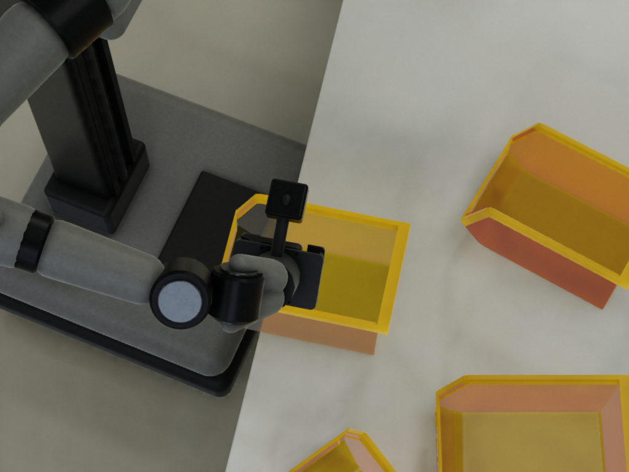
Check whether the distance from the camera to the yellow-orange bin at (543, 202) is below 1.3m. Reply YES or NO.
NO
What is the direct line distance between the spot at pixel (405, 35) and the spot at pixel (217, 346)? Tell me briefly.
roughly 0.7m
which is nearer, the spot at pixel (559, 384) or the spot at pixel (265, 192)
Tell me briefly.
the spot at pixel (559, 384)
